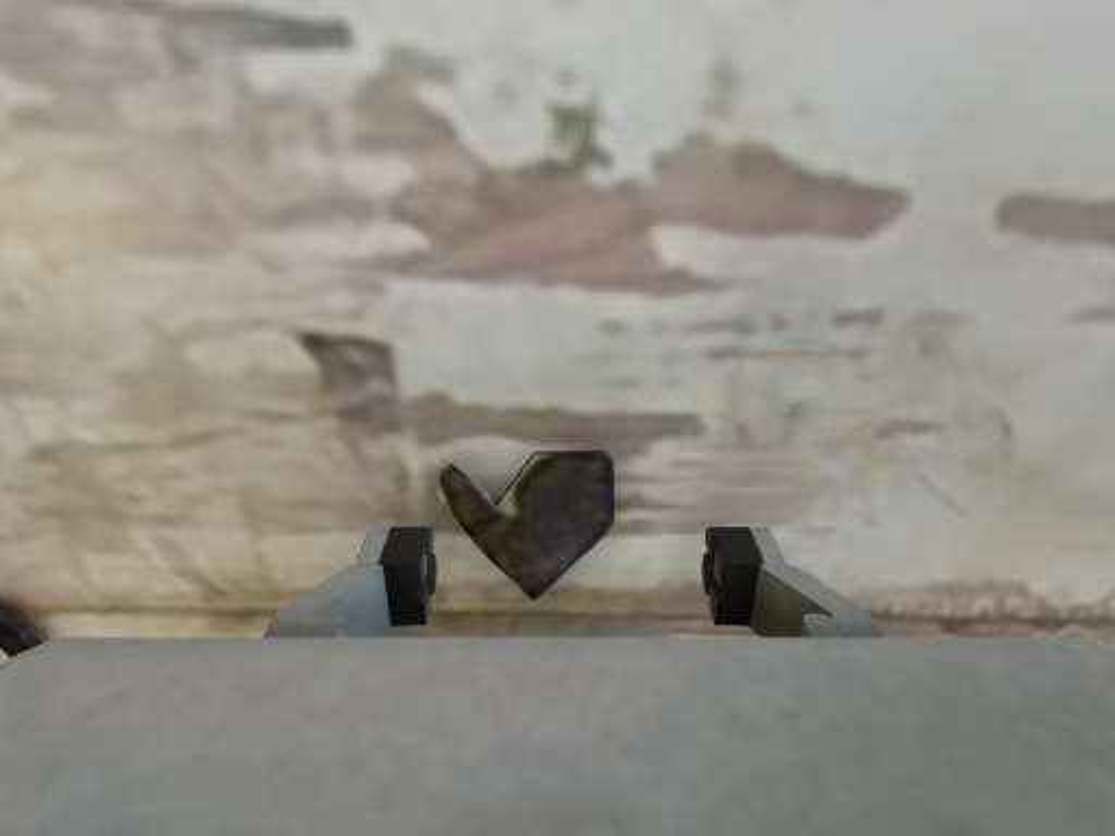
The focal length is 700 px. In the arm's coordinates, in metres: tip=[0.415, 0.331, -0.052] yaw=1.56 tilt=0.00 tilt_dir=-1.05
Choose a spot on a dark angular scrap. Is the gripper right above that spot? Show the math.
Dark angular scrap: at (552, 501)
Going straight down, the gripper lands at: (568, 500)
Error right in the picture ≈ -0.004 m
Error up in the picture ≈ -0.001 m
Picture right, in the arm's axes = (cos(yaw), sin(yaw)) = (cos(1.56), sin(1.56)) = (0.011, 1.000)
Picture up, in the arm's axes = (-sin(yaw), cos(yaw)) = (-1.000, 0.011)
Move = error right * picture right + error up * picture up = -0.004 * (0.011, 1.000) + (-0.001) * (-1.000, 0.011) = (0.001, -0.004) m
Goal = tip + move = (0.415, 0.331) + (0.001, -0.004) = (0.416, 0.327) m
Distance to move = sqrt(0.001^2 + (-0.004)^2) = 0.004 m
Lined up (within 0.02 m)? 0.004 < 0.02, so yes
